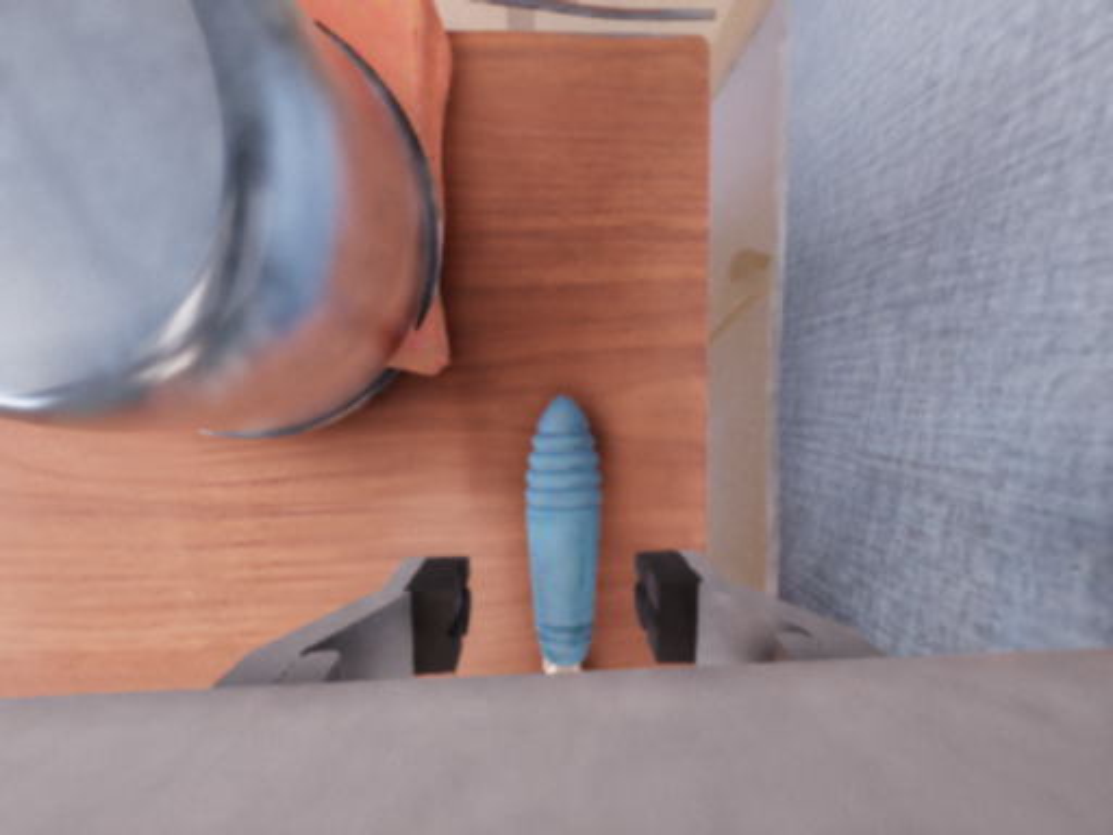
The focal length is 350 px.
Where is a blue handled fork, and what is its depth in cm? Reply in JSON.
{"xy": [566, 496], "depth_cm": 10.0}
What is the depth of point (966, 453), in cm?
11.8
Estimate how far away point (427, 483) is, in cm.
11.5
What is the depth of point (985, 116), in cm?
13.0
